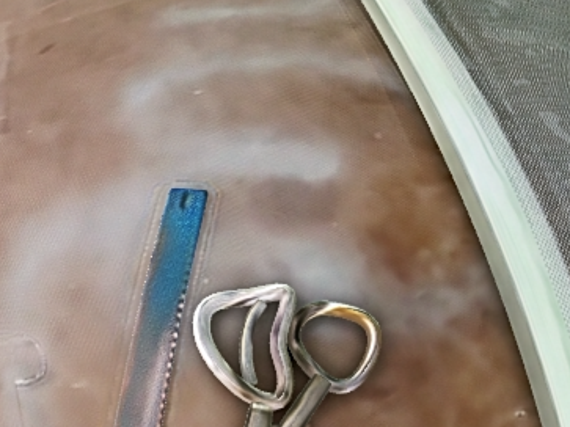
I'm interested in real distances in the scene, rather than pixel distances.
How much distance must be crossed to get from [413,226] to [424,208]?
16 millimetres

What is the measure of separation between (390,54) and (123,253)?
0.817ft

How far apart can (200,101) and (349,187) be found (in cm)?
12.6

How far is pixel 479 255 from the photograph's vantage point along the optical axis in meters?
0.267

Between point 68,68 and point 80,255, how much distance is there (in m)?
0.178

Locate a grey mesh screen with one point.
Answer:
(559,66)

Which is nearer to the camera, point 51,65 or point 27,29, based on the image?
point 51,65

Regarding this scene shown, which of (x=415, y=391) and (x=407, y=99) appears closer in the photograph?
(x=415, y=391)

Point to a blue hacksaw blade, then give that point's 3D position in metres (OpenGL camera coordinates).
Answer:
(143, 397), at (-0.077, -0.098, -0.227)

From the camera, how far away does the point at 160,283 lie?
0.257 metres

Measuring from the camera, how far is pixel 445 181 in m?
0.291

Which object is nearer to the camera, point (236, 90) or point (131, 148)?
point (131, 148)

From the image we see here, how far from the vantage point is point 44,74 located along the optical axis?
347 mm

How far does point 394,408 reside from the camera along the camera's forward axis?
8.87 inches

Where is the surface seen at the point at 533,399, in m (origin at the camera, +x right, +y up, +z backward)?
(0.145, -0.104, -0.224)

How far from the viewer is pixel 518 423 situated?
218mm

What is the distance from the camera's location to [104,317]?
0.822ft

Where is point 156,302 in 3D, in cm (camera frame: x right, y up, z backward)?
(-7.4, -5.0, -25.2)

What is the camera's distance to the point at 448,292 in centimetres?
25.6
